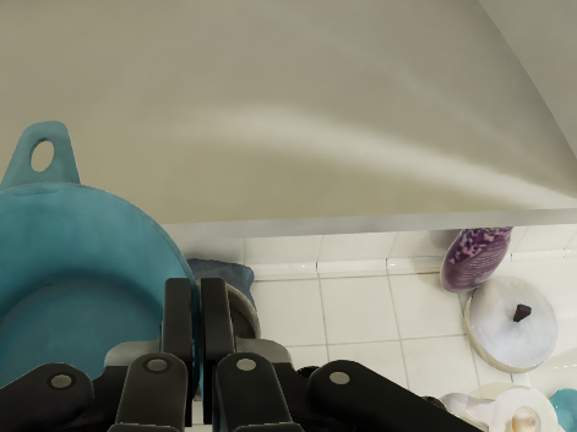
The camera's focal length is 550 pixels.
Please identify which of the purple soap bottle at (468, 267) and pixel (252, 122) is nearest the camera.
Pixel (252, 122).
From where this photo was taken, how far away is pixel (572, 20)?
Around 0.318 meters.
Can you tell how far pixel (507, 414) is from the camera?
Around 0.578 meters.
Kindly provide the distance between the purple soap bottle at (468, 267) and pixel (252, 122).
Around 0.543 meters.
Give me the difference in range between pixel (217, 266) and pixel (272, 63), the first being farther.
Around 0.415 meters.
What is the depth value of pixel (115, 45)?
Around 0.379 meters.
